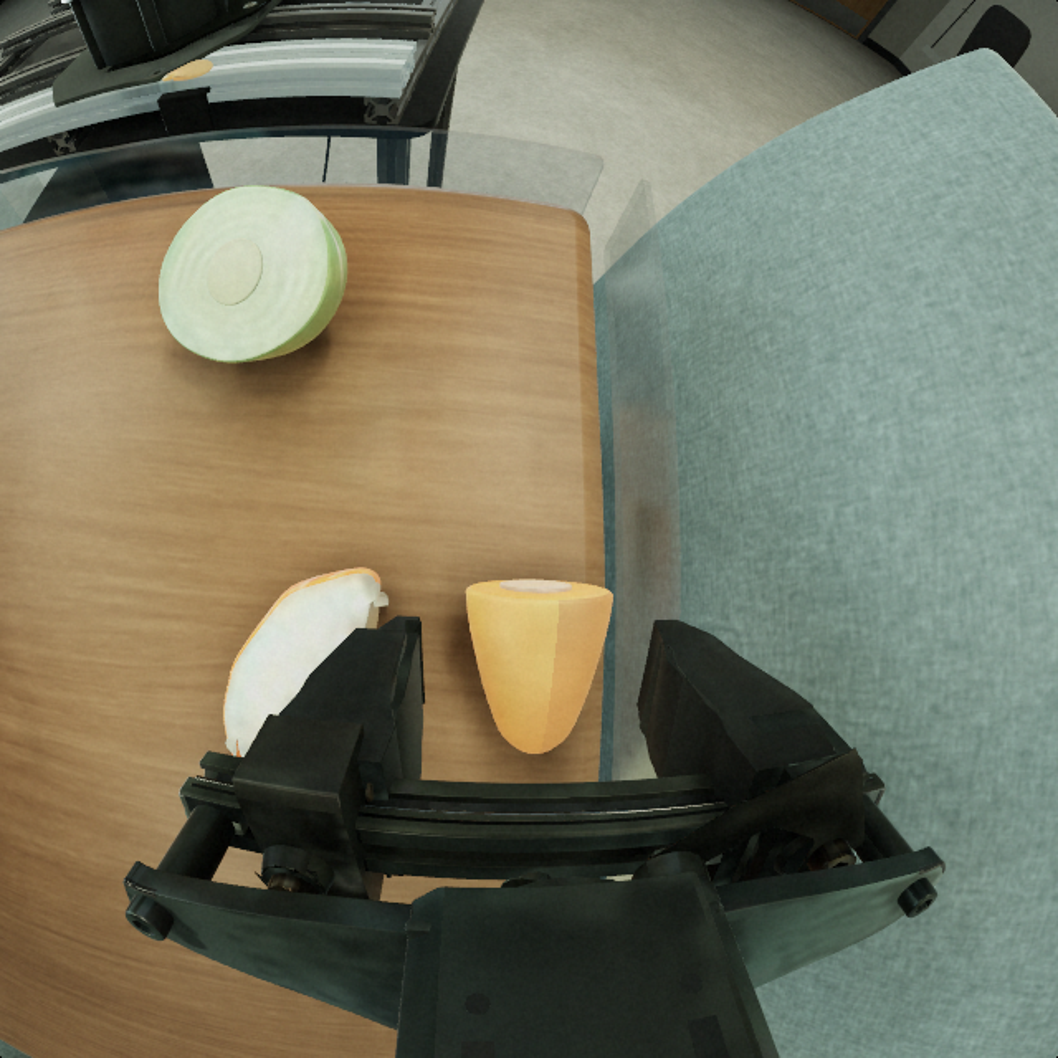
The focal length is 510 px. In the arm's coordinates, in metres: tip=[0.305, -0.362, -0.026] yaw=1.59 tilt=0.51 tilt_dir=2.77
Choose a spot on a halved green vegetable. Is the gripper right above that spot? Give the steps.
Halved green vegetable: pixel (223, 286)
Where the gripper would land: (526, 658)
Offset right in the picture ≈ -0.084 m
Offset up in the picture ≈ 0.093 m
Picture right, in the arm's axes = (cos(yaw), sin(yaw)) = (cos(1.59), sin(1.59)) = (-0.019, 1.000)
Picture up, in the arm's axes = (-sin(yaw), cos(yaw)) = (-1.000, -0.019)
Move = offset right · picture right + offset up · picture up = -0.084 · (-0.019, 1.000) + 0.093 · (-1.000, -0.019) = (-0.091, -0.086) m
Target = tip + move = (0.305, -0.362) + (-0.091, -0.086) = (0.214, -0.448) m
Length of the move = √((-0.091)² + (-0.086)²) = 0.125 m
Lined up (within 0.02 m)? 0.125 ≥ 0.02, so no
